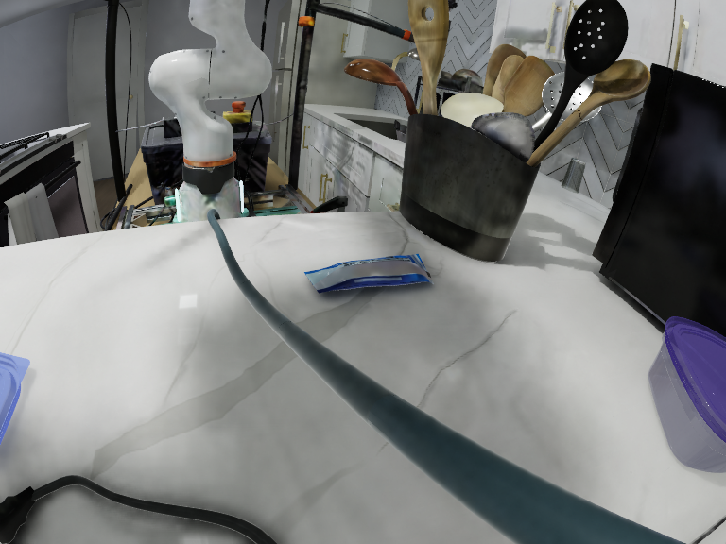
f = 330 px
Along the viewing direction, how far away is the black slotted spoon at column 577, row 75 in cm? Reply in plain English. Answer: About 26.4 cm.
What is the distance between the light wooden spoon at column 613, row 87 and the dark teal cable at column 508, row 510, measured point to point in cm? Reply in plain English. Answer: Around 43.0 cm, point to point.
Tell me the distance between the black power cord at column 252, row 535 and the black slotted spoon at column 577, row 75. Give it in cm. Reply in plain English. Answer: About 47.4 cm.
Please give distance of the brown cooking utensil at column 372, row 74 from the spot at pixel column 175, row 489. Give it in cm. Reply in plain English. Answer: Roughly 48.9 cm.
For this image, determine the depth of the light wooden spoon at column 613, row 87. Give it in cm. Reply in plain English. Answer: Roughly 25.8 cm.
